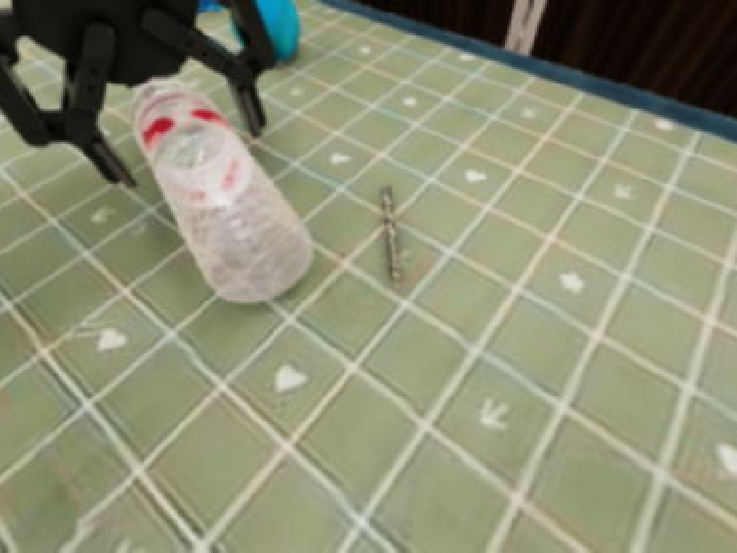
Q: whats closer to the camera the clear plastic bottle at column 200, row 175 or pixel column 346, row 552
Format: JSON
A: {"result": "pixel column 346, row 552"}
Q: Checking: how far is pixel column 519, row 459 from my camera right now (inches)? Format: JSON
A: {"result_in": 6.6}
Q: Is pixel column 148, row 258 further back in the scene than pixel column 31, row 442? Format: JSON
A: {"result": true}
